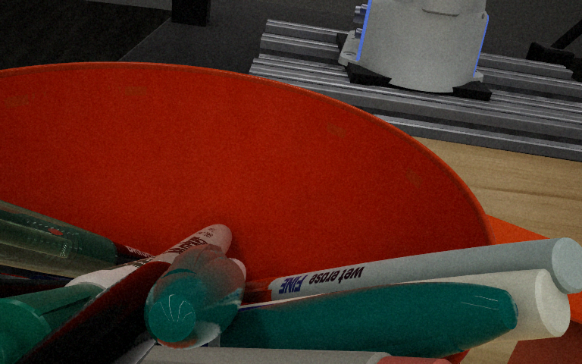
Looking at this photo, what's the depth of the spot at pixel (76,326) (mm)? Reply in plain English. The spot at pixel (76,326) appears at a camera distance of 64 mm.
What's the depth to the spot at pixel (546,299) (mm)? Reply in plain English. From the viewpoint of this photo, the spot at pixel (546,299) is 61 mm away.
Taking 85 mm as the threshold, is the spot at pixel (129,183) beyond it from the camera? yes
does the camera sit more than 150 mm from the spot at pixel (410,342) no
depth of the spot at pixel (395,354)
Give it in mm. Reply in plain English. The distance from the camera to the spot at pixel (395,354) is 63 mm.
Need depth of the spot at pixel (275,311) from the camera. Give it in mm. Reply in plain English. The camera is separated from the spot at pixel (275,311) by 81 mm.
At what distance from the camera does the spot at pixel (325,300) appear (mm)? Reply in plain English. The estimated depth of the spot at pixel (325,300) from the camera is 74 mm.
